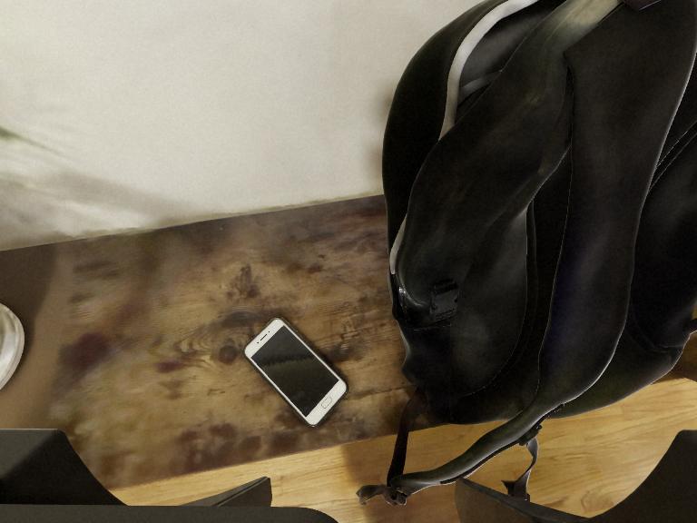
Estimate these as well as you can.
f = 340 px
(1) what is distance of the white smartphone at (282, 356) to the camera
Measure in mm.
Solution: 451 mm.
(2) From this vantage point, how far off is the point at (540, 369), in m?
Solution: 0.284 m.
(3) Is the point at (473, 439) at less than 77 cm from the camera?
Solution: No.
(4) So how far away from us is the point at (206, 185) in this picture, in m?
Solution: 0.509 m.
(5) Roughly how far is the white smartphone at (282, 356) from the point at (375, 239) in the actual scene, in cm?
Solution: 22.1 cm.
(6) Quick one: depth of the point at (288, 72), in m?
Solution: 0.370 m.
